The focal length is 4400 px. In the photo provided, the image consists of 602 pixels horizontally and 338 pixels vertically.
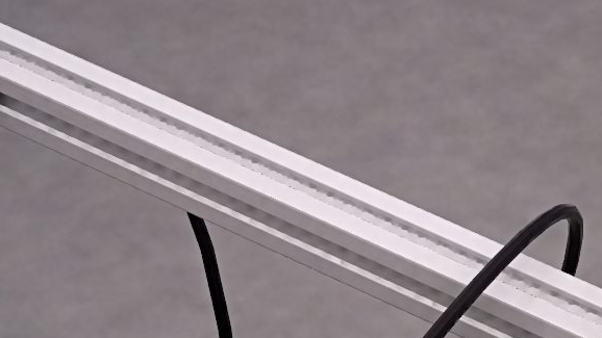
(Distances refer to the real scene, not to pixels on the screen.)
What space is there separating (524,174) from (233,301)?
0.19 metres

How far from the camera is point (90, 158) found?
4.142 ft

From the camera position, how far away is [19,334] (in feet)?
7.47

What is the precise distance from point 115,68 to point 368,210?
4.107 ft

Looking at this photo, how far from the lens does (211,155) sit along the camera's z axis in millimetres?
1235

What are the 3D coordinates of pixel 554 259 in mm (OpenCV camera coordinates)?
(133, 48, 2312)

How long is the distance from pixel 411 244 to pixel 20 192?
118.7 cm

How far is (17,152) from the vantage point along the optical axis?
2402 mm

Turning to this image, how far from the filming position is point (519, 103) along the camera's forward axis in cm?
242.5

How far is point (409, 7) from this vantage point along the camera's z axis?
2501mm

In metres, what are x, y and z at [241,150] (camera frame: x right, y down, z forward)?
(-0.017, -0.005, 1.238)

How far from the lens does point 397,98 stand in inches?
95.74

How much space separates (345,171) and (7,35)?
110.2cm

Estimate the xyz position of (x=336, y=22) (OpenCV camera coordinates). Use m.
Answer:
(0.020, -0.083, 2.492)

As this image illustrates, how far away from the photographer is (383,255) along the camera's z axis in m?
1.20

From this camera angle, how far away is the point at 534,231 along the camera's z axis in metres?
1.16

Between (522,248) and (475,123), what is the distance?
1.26m
